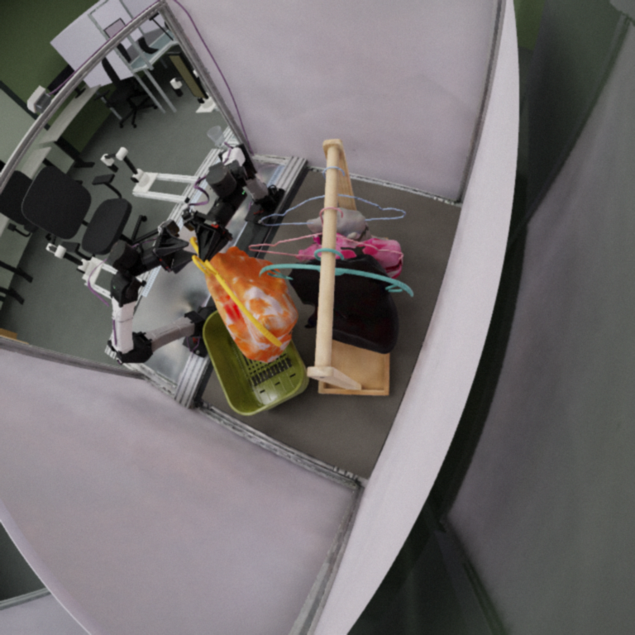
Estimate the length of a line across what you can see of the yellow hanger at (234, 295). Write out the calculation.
Actual span ~ 27.4 cm
Edge pixels: (194, 255), (281, 344)
Apparent span = sqrt((281 - 194)**2 + (344 - 255)**2) = 124 px
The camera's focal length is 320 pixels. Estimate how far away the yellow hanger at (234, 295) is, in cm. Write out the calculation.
Depth = focal length * actual span / apparent span = 320 * 27.4 / 124 = 70.7 cm
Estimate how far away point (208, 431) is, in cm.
106.1
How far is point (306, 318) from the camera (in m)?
1.200
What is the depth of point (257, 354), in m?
0.872
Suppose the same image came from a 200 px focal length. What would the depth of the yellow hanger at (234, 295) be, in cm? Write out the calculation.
Depth = focal length * actual span / apparent span = 200 * 27.4 / 124 = 44.2 cm
